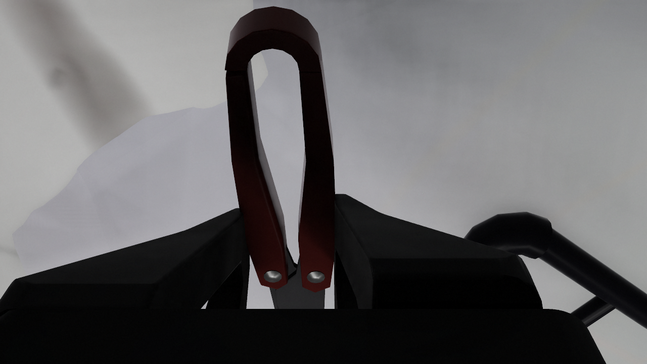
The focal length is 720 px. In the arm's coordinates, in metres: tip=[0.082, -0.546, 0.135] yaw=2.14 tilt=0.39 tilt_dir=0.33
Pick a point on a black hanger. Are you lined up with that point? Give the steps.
Black hanger: pixel (546, 242)
Spot straight below the gripper: (321, 40)
Offset right in the image: about 0.069 m
Offset up in the image: about -0.039 m
Image right, in the arm's axes = (cos(yaw), sin(yaw)) = (cos(2.14), sin(2.14)) = (-0.539, 0.842)
Image up, in the arm's axes = (-sin(yaw), cos(yaw)) = (-0.842, -0.539)
Move = offset right * image right + offset up * image up = 0.069 * (-0.539, 0.842) + (-0.039) * (-0.842, -0.539) = (-0.004, 0.079) m
Target = tip + move = (0.082, -0.546) + (-0.004, 0.079) = (0.078, -0.467) m
Distance to move = sqrt((-0.004)^2 + 0.079^2) = 0.079 m
Lined up (within 0.02 m)? 0.079 >= 0.02, so no
